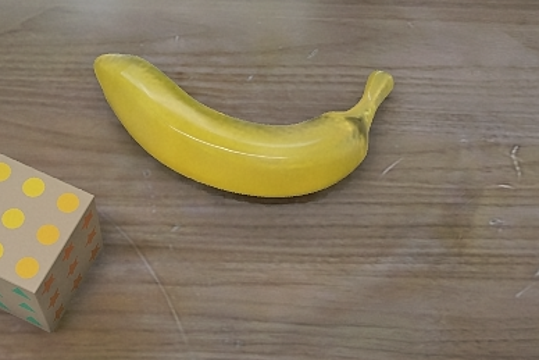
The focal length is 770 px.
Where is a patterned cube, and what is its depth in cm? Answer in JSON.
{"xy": [24, 249], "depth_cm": 35.2}
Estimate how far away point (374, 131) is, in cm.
44.9
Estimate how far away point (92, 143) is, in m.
0.44
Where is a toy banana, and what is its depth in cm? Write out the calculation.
Pixel: (252, 166)
Opposite edges: (119, 120), (367, 136)
Span in pixels = √((367 - 119)² + (136 - 120)²) = 249 px
Actual span ≈ 13.5 cm
Distance = focal length · actual span / span in pixels = 770 · 13.5 / 249 = 41.7 cm
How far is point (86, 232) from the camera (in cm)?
37.7
